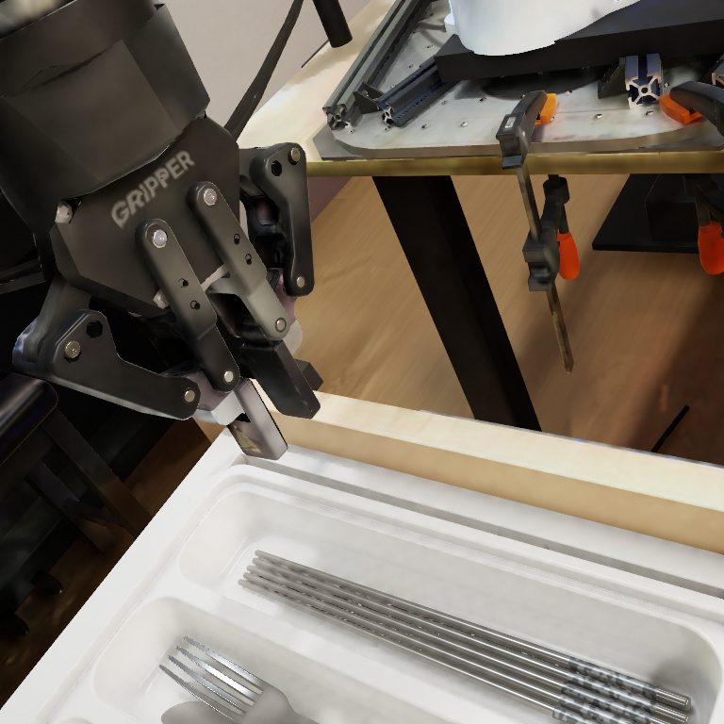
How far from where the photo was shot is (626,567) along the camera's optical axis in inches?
13.13

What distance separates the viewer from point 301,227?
1.069 ft

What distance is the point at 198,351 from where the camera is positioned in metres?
0.295

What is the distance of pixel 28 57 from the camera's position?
0.228 meters

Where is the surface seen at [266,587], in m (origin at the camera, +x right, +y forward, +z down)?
(-0.050, 0.439, 0.118)

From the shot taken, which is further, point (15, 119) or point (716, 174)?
point (716, 174)

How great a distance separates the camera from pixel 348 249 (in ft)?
6.946

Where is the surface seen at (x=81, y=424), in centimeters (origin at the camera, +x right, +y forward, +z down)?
(-57.7, 173.6, 12.9)

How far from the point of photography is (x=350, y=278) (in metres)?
2.017

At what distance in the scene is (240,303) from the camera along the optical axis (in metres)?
0.332

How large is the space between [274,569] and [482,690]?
13.2 centimetres

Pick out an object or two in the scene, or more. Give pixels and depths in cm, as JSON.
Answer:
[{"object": "table fork", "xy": [265, 710], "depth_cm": 38.4}, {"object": "steel chopstick", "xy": [465, 649], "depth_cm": 36.6}, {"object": "dark seat", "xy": [41, 418], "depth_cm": 120.7}]

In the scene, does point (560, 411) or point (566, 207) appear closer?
point (560, 411)

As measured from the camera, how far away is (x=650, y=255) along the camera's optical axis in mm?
1672

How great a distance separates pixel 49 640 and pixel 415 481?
4.413ft

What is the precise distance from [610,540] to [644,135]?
379mm

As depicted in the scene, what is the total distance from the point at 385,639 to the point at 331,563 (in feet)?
0.199

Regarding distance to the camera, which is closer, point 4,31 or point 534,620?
point 4,31
